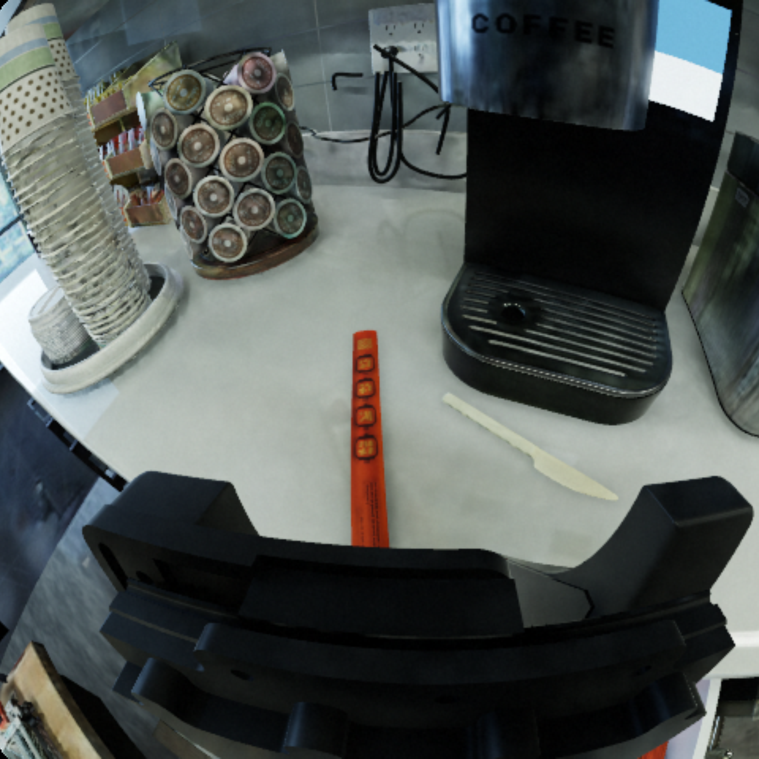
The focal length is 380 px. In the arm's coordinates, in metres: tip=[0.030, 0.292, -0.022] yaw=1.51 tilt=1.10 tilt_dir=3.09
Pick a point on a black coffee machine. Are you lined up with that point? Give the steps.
Black coffee machine: pixel (633, 78)
Spot straight below the gripper: (427, 588)
Offset right in the picture ≈ 0.102 m
Offset up in the picture ≈ 0.146 m
Picture right, in the arm's axes = (cos(yaw), sin(yaw)) = (cos(1.51), sin(1.51)) = (0.061, 0.998)
Picture up, in the arm's axes = (-sin(yaw), cos(yaw)) = (-0.998, 0.061)
Move = offset right * picture right + offset up * picture up = 0.102 * (0.061, 0.998) + 0.146 * (-0.998, 0.061) = (-0.139, 0.111) m
Goal = tip + move = (0.030, 0.292) + (-0.139, 0.111) = (-0.109, 0.403) m
Distance to move = sqrt((-0.139)^2 + 0.111^2) = 0.178 m
Lined up (within 0.02 m)? 0.178 >= 0.02, so no
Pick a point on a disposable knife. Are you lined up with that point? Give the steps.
Disposable knife: pixel (557, 470)
Spot straight below the gripper: (427, 588)
Offset right in the picture ≈ 0.089 m
Offset up in the picture ≈ 0.077 m
Picture right, in the arm's axes = (cos(yaw), sin(yaw)) = (cos(1.51), sin(1.51)) = (0.061, 0.998)
Picture up, in the arm's axes = (-sin(yaw), cos(yaw)) = (-0.998, 0.061)
Move = offset right * picture right + offset up * picture up = 0.089 * (0.061, 0.998) + 0.077 * (-0.998, 0.061) = (-0.071, 0.094) m
Goal = tip + move = (0.030, 0.292) + (-0.071, 0.094) = (-0.041, 0.386) m
Distance to move = sqrt((-0.071)^2 + 0.094^2) = 0.118 m
Lined up (within 0.02 m)? 0.118 >= 0.02, so no
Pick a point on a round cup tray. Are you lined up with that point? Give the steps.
Round cup tray: pixel (165, 301)
Spot straight below the gripper: (427, 588)
Offset right in the picture ≈ -0.306 m
Offset up in the picture ≈ 0.269 m
Picture right, in the arm's axes = (cos(yaw), sin(yaw)) = (cos(1.51), sin(1.51)) = (0.061, 0.998)
Picture up, in the arm's axes = (-sin(yaw), cos(yaw)) = (-0.998, 0.061)
Move = offset right * picture right + offset up * picture up = -0.306 * (0.061, 0.998) + 0.269 * (-0.998, 0.061) = (-0.287, -0.289) m
Goal = tip + move = (0.030, 0.292) + (-0.287, -0.289) = (-0.257, 0.003) m
Distance to move = sqrt((-0.287)^2 + (-0.289)^2) = 0.407 m
Lined up (within 0.02 m)? 0.407 >= 0.02, so no
